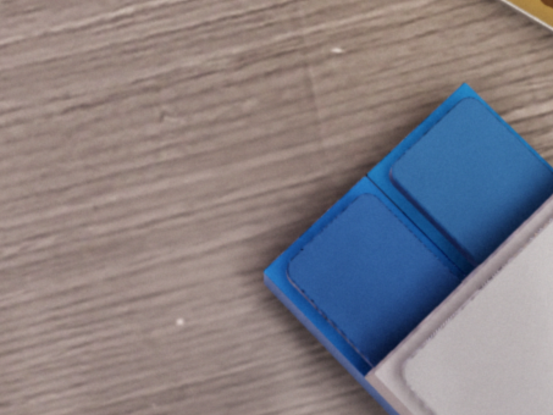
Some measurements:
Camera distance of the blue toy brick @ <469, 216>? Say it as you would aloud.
two hundred seven millimetres

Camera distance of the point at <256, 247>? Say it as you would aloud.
two hundred twenty-nine millimetres

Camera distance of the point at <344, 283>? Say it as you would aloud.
two hundred three millimetres

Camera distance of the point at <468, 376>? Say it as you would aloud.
one hundred eighty millimetres

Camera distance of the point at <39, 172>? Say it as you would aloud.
two hundred thirty-three millimetres

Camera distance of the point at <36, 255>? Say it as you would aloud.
two hundred twenty-eight millimetres

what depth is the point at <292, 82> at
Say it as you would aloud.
two hundred thirty-eight millimetres

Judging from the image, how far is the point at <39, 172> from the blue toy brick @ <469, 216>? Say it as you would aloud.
one hundred four millimetres

